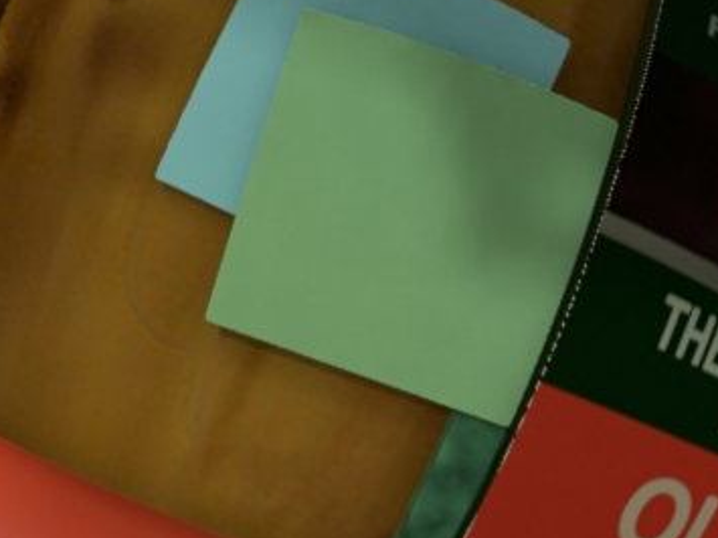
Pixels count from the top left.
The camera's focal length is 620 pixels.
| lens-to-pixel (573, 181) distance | 17.2 cm |
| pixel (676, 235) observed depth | 16.8 cm |
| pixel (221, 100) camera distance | 17.4 cm |
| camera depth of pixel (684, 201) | 16.8 cm |
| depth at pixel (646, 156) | 16.7 cm |
